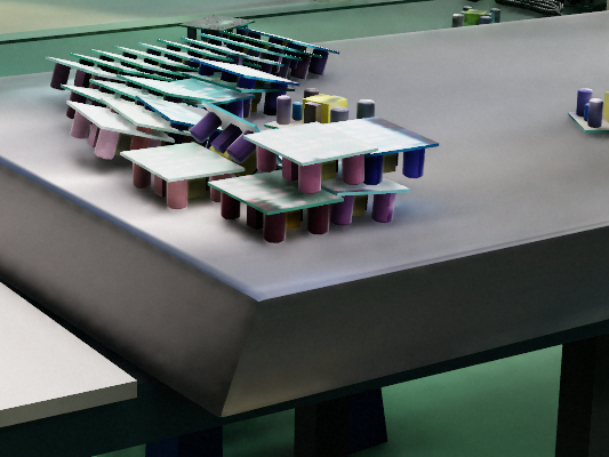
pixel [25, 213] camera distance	34.9 in.
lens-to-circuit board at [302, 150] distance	31.4 in.
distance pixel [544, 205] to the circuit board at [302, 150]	5.1 in.
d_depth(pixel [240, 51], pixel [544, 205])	8.8 in.
